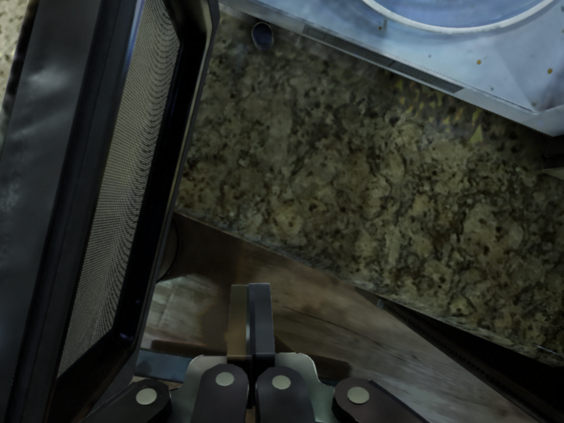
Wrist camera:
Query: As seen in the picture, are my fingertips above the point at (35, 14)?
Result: No
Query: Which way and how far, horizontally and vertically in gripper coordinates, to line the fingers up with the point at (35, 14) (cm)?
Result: Left 8.4 cm, up 9.0 cm
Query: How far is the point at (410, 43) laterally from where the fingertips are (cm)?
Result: Right 14.6 cm
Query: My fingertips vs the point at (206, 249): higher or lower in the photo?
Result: Lower
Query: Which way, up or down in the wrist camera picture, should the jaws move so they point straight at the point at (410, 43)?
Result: Up
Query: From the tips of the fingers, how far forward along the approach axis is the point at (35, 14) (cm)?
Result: 6.5 cm
